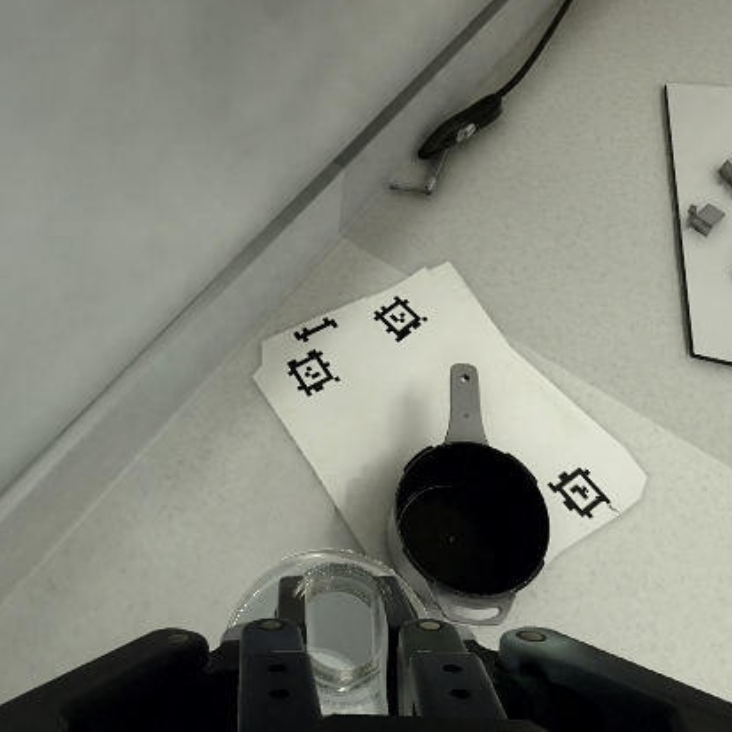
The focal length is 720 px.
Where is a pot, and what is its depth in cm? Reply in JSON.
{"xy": [477, 509], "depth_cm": 60.0}
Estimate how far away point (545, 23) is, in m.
0.949
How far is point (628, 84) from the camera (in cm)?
88.7
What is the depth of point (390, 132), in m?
0.725
